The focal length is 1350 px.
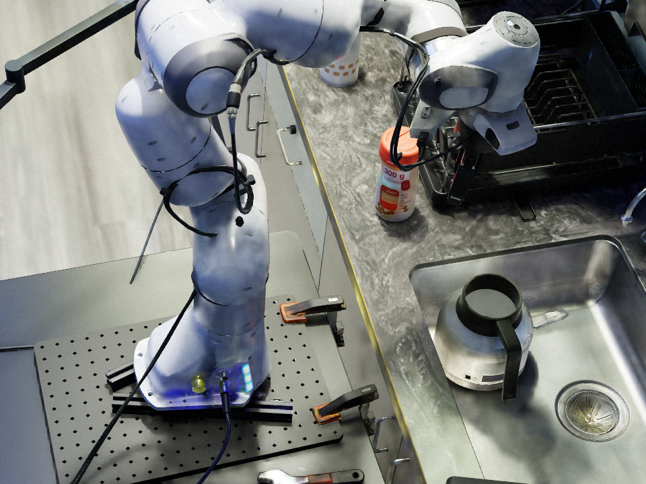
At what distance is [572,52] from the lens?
2.710m

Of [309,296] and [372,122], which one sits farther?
[372,122]

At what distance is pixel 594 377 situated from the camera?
2.369 metres

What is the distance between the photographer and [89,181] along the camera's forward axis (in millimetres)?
3578

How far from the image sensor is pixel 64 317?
231.8 centimetres

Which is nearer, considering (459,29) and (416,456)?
(459,29)

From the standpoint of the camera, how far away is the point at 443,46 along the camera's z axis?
1.882 metres

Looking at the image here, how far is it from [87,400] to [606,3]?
1.262m

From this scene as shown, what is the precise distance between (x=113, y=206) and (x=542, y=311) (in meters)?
1.441

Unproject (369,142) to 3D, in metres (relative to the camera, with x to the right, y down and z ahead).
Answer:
(0.085, -0.185, 2.511)

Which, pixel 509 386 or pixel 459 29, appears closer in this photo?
pixel 459 29

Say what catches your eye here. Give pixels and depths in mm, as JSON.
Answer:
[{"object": "red lidded bottle", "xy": [389, 181], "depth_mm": 2309}, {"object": "pot", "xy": [471, 323], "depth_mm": 2253}, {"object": "black container", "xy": [616, 96], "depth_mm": 2437}, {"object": "sink strainer", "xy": [593, 421], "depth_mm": 2343}]

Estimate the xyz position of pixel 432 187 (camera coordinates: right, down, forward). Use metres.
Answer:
(0.192, -0.096, 2.383)

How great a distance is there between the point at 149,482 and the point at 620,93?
107.2 cm

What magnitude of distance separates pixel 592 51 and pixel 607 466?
771mm

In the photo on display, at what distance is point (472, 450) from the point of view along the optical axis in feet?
6.828

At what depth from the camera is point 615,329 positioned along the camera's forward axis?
242.4 cm

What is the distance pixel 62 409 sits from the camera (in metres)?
2.180
